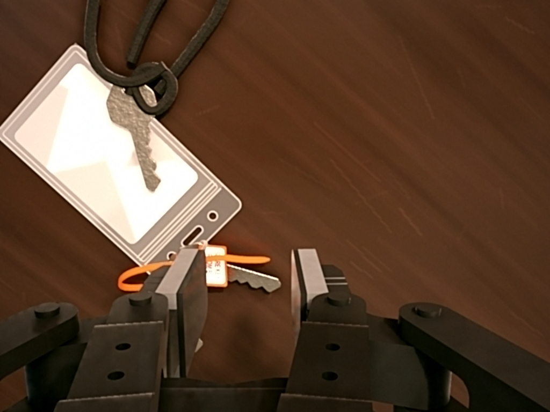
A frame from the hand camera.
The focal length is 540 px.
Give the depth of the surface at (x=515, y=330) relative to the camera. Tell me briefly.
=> Estimated at 297 mm.
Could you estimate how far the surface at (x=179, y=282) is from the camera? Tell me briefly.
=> Roughly 134 mm.
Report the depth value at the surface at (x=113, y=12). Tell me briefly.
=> Looks like 258 mm.
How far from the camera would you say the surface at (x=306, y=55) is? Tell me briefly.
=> Around 262 mm.
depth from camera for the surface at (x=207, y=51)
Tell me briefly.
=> Approximately 262 mm.
